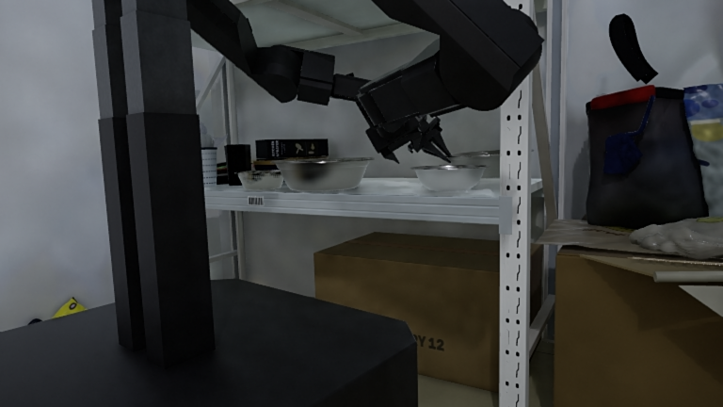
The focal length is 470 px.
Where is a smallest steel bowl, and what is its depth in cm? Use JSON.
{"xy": [275, 182], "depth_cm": 116.5}
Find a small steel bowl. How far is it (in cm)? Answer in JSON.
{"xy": [446, 178], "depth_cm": 94.7}
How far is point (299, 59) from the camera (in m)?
1.121
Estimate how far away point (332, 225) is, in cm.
163.9
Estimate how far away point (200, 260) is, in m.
0.678
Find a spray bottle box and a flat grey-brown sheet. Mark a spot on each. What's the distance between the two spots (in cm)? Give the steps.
Spray bottle box: pixel (296, 148), depth: about 145.7 cm
Flat grey-brown sheet: pixel (565, 234), depth: about 91.4 cm
Offset in the image plane: about 64.8 cm
Depth offset = 145.7 - 91.4 = 54.3 cm
Straight-line distance = sqrt(offset in the image plane^2 + depth offset^2) = sqrt(64.8^2 + 54.3^2) = 84.5 cm
